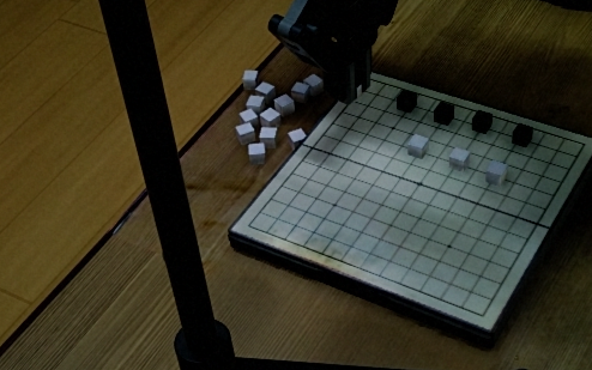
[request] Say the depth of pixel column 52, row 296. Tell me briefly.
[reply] 718 millimetres or so.
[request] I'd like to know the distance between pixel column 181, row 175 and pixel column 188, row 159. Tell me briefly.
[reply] 353 millimetres or so.
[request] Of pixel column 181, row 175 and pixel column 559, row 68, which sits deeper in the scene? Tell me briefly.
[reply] My answer is pixel column 559, row 68.
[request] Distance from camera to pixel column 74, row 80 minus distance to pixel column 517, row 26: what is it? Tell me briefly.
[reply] The gap is 1220 millimetres.
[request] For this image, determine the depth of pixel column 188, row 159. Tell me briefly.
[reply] Its depth is about 802 millimetres.
